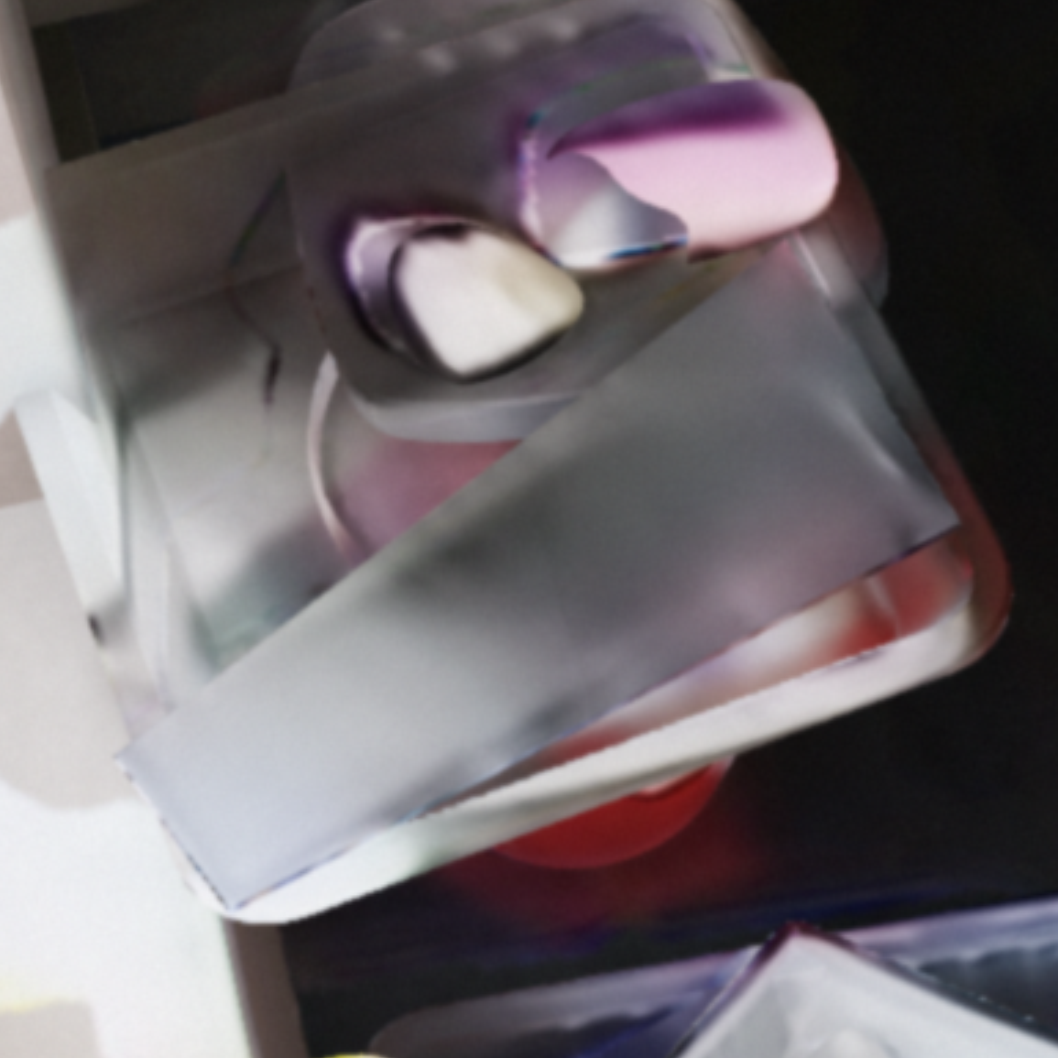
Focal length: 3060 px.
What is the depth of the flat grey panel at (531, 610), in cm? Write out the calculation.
True size ≈ 18.7 cm
Opposite edges: (179, 846), (873, 383)
Size in pixels = √((873 - 179)² + (846 - 383)²) = 834 px
Depth = focal length · true size / size in pixels = 3060 · 18.7 / 834 = 68.6 cm
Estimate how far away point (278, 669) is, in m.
0.665
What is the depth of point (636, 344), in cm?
71.8
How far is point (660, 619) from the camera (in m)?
0.668
